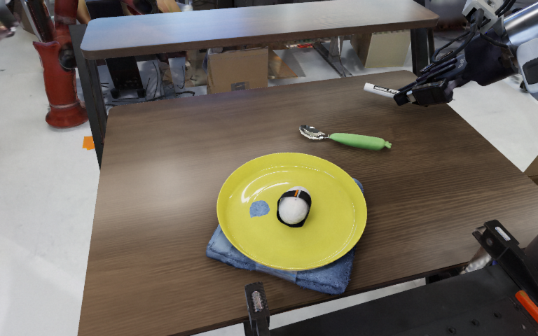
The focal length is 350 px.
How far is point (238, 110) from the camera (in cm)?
64.7
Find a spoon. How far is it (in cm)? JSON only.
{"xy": [343, 138], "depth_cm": 56.5}
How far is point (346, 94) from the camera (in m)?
0.688
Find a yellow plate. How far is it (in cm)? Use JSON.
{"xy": [323, 246], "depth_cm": 40.2}
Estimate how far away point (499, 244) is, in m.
0.355
